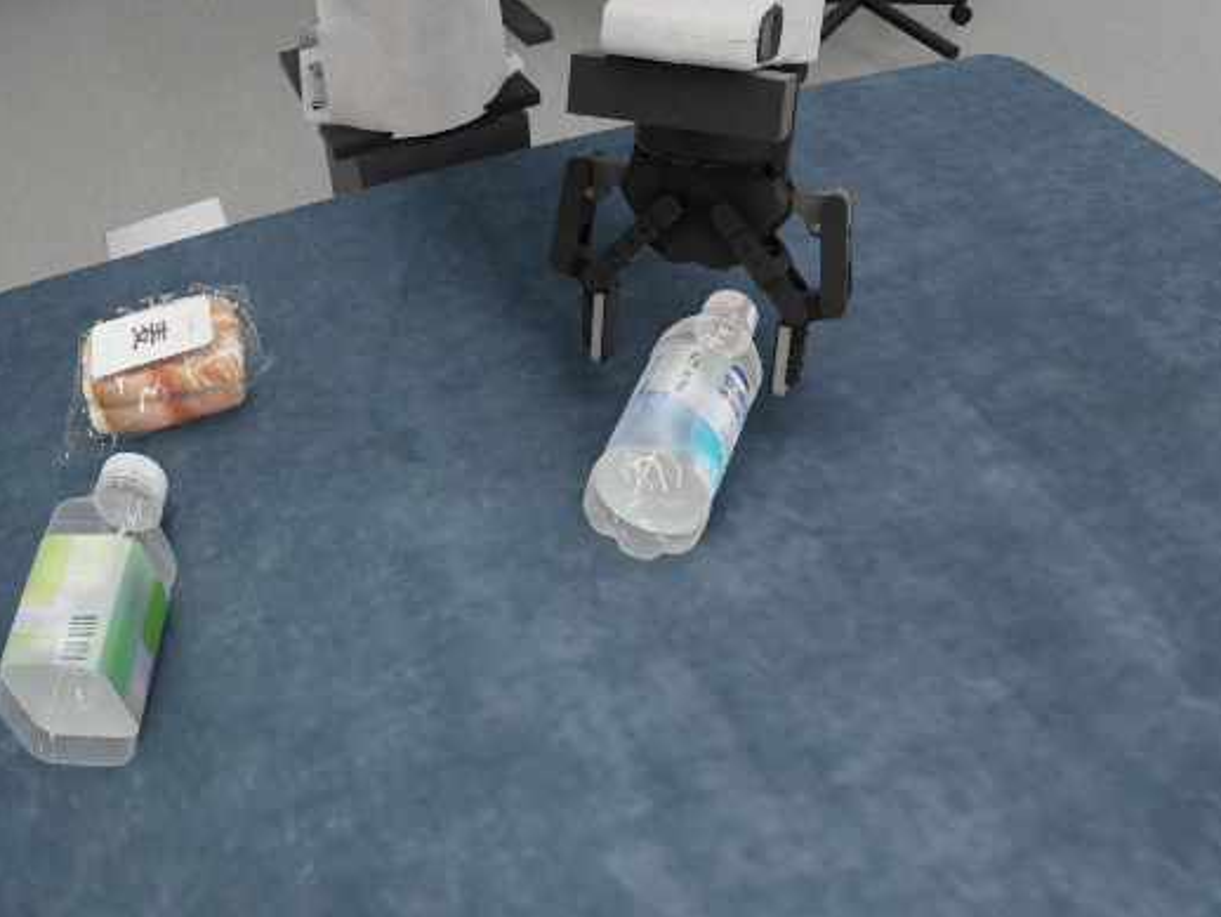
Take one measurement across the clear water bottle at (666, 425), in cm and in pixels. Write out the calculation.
True span ≈ 5.4 cm
Edges: (627, 406), (729, 457)
Span in pixels = sqrt((729 - 627)^2 + (457 - 406)^2) = 114 px
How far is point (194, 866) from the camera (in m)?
0.381
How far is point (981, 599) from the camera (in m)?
0.519
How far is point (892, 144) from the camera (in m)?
0.849
